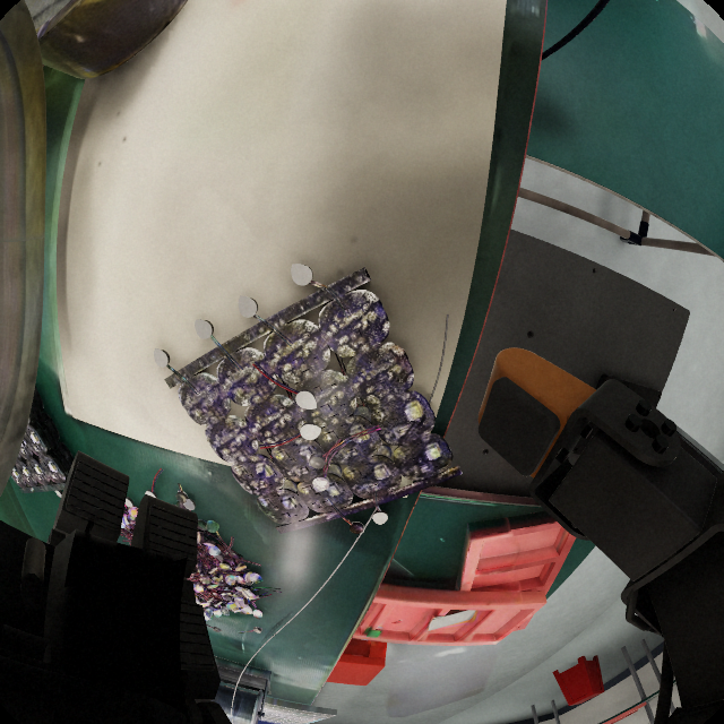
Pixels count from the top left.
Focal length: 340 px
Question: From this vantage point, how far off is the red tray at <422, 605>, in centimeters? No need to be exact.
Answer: approx. 61 cm

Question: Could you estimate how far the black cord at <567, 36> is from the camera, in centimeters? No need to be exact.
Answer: approx. 14 cm

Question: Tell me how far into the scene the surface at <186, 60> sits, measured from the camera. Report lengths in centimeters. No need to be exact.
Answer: approx. 9 cm

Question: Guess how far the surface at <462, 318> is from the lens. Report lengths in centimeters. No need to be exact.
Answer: approx. 13 cm

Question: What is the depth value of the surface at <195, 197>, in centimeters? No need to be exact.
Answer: approx. 12 cm

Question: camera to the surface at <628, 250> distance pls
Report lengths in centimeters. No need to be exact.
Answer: approx. 81 cm

